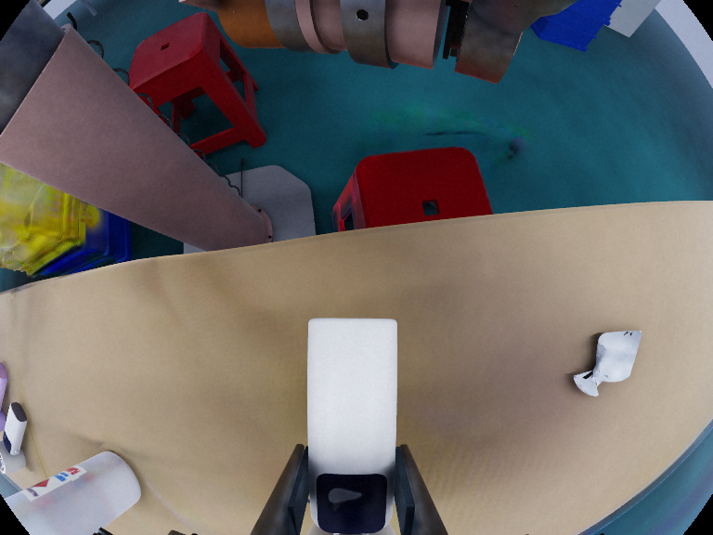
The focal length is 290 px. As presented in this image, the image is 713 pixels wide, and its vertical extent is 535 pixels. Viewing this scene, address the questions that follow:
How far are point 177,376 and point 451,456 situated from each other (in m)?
0.228

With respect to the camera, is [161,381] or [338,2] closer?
[338,2]

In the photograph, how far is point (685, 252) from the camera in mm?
203

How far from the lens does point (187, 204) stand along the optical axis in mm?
449

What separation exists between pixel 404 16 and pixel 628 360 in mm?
310

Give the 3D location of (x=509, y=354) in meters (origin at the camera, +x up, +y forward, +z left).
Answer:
(-0.067, 0.195, -0.117)

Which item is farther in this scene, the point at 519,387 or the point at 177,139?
the point at 177,139

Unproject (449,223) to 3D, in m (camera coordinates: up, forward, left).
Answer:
(0.033, 0.210, -0.070)

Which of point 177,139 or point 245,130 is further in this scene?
point 245,130

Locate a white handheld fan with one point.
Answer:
[364,473]

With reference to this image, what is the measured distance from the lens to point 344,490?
0.315 feet

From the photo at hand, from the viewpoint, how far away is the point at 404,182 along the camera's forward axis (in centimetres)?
47.8

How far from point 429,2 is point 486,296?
0.621 ft

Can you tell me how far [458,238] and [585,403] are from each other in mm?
198

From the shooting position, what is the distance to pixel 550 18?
0.904 m

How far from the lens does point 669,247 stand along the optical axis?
0.670 ft

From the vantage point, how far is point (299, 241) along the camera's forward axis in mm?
209

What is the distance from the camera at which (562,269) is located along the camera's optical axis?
203mm
